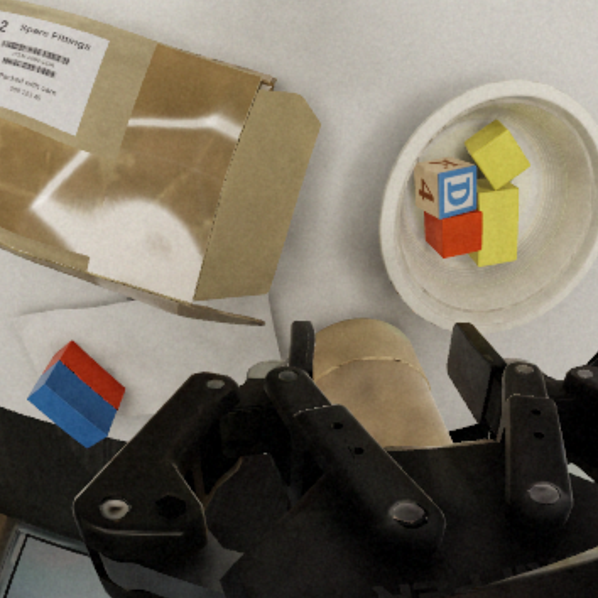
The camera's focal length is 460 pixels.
As the crow flies, the long blue block at column 86, row 409 to the point at column 301, row 92 is 262 millimeters.
The distance separating the yellow cube block at column 504, row 161 and the point at column 532, row 147 is roughly 48 millimeters.
The camera sees the brown cardboard box at column 9, row 157 at a depth of 193 millimeters.
The yellow cube block at column 504, row 161 appears at a camera distance of 240 millimeters.
